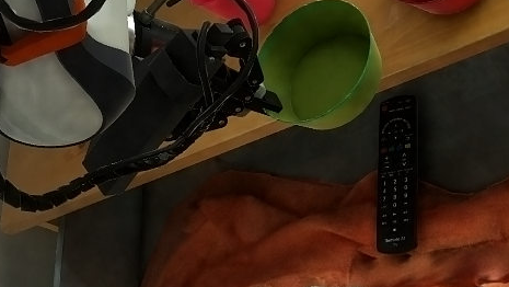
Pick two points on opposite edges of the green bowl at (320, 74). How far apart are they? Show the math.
Physical span ≈ 12.1 cm
Endpoints: (313, 1), (326, 129)
Apparent span = √((326 - 313)² + (129 - 1)²) = 129 px
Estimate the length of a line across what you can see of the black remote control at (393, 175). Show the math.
Physical span ≈ 5.2 cm
Endpoints: (377, 175), (417, 175)
Apparent span = 417 - 377 = 40 px
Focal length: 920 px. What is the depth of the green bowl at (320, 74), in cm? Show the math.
Distance from the camera = focal length · physical span / apparent span = 920 · 12.1 / 129 = 86.3 cm
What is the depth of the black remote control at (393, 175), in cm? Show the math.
Distance from the camera = focal length · physical span / apparent span = 920 · 5.2 / 40 = 119.6 cm
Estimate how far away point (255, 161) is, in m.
1.332
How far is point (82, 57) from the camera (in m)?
0.509
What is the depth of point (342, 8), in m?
0.829
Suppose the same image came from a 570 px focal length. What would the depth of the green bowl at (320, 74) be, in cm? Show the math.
Distance from the camera = focal length · physical span / apparent span = 570 · 12.1 / 129 = 53.5 cm
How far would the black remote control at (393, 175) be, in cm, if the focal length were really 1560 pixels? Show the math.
Distance from the camera = focal length · physical span / apparent span = 1560 · 5.2 / 40 = 202.8 cm
